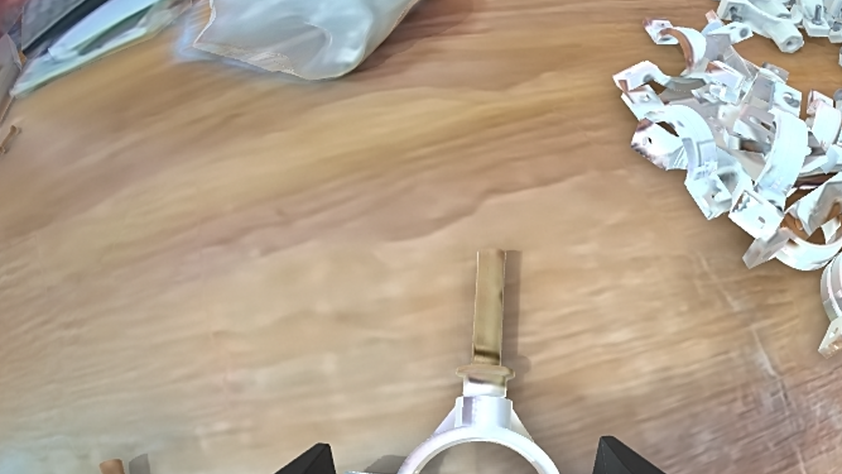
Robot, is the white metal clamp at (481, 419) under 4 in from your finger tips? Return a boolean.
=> true
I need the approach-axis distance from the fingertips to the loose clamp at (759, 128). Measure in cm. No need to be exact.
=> 13 cm
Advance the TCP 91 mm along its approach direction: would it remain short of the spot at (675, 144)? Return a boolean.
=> true
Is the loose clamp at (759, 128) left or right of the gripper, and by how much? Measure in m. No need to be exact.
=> 0.14 m to the right
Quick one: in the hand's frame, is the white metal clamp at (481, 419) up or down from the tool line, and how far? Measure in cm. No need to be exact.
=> 3 cm down
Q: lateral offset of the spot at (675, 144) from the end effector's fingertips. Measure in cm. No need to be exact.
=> 10 cm to the right
